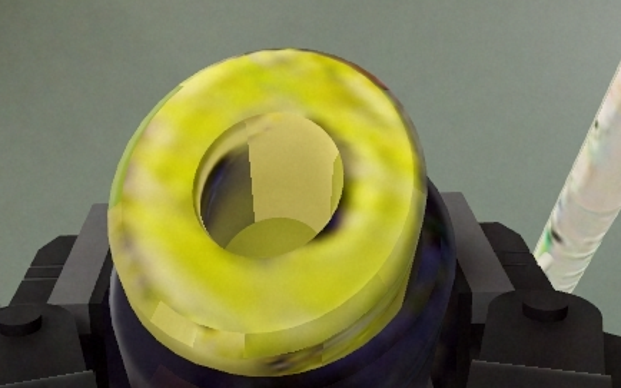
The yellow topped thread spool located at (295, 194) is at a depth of 12.8 cm.
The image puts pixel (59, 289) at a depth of 12.4 cm.
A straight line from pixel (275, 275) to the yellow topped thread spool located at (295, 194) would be 2.5 cm long.
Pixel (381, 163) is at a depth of 11.0 cm.
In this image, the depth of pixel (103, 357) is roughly 12.3 cm.
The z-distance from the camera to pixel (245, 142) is 11.5 cm.
